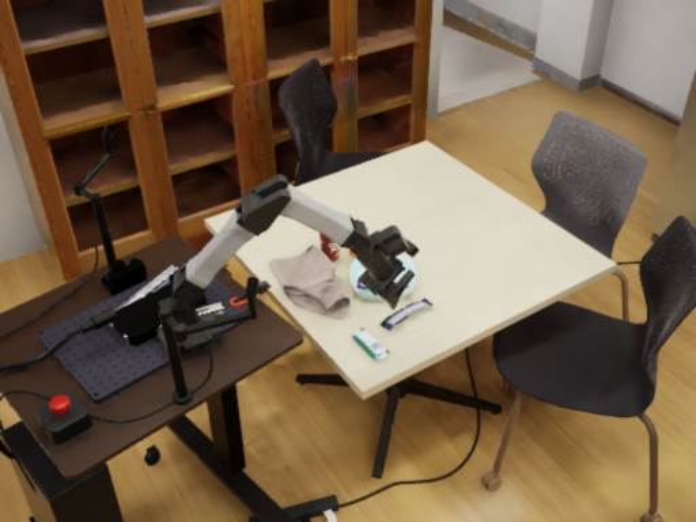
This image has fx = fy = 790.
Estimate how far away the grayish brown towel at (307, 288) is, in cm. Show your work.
Physical span ≈ 14.6 cm
Edge pixels: (289, 300), (334, 273)
Span in pixels = √((334 - 289)² + (300 - 273)²) = 52 px
Depth = focal length · physical span / span in pixels = 790 · 14.6 / 52 = 221.8 cm
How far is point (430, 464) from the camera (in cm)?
263.2
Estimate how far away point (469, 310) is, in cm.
217.9
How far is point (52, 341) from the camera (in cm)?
195.2
